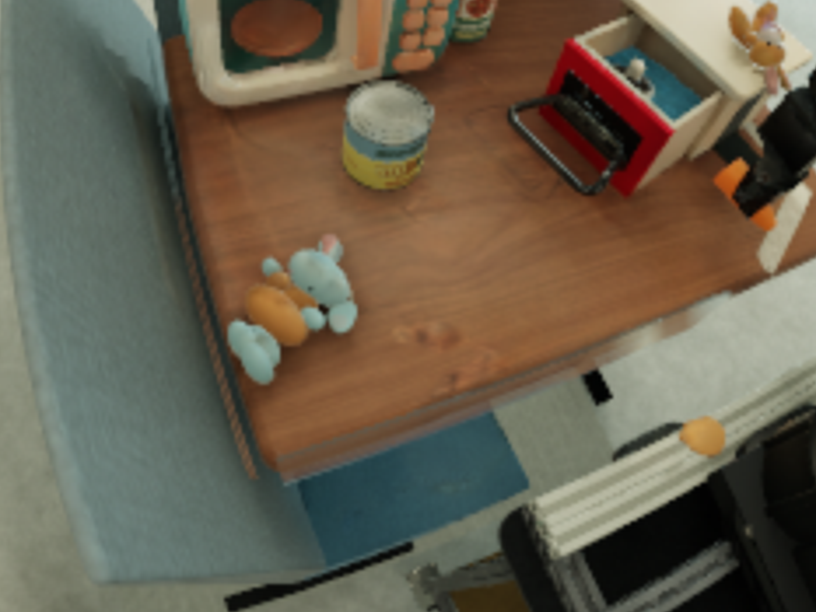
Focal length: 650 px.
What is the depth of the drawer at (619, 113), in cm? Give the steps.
Real size: about 12.6 cm
Endpoints: (560, 59), (671, 160)
Size in the image = sqrt((671 - 560)^2 + (160 - 59)^2) = 150 px
Distance = focal length * real size / size in the image = 650 * 12.6 / 150 = 54.6 cm
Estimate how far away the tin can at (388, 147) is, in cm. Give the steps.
Real size: about 8.2 cm
Endpoints: (388, 80), (388, 188)
Size in the image = 188 - 80 = 108 px
Distance = focal length * real size / size in the image = 650 * 8.2 / 108 = 49.4 cm
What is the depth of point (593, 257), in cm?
49.6
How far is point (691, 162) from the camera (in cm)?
57.9
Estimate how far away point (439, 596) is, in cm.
78.0
